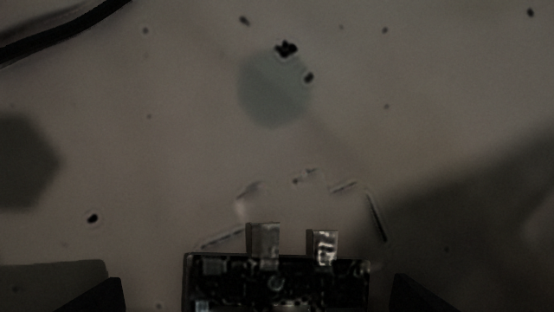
Query: Measure the black cord at (74, 28) to point (258, 269), straight line.
1. 6 cm
2. 10 cm
Result: 2
Query: How far away from the viewer does the black cord at (74, 28) sit?
1. 9 cm
2. 6 cm
3. 17 cm
4. 12 cm
Result: 4
Query: How far are point (283, 292) and point (60, 34) from each other?
1. 5 cm
2. 12 cm
Result: 2
Query: What's the z-distance of point (269, 263) from the camera?
1. 12 cm
2. 6 cm
Result: 1
Query: Depth reading at point (224, 292)?
1. 12 cm
2. 20 cm
3. 33 cm
Result: 1
Query: i need the depth for point (336, 256)
1. 4 cm
2. 12 cm
3. 7 cm
Result: 2
Query: What's the z-distance of point (114, 3) from the camera?
1. 6 cm
2. 43 cm
3. 23 cm
4. 12 cm
Result: 4
Query: How much is the distance from point (114, 3) to point (224, 292)?
1. 22 cm
2. 10 cm
Result: 2
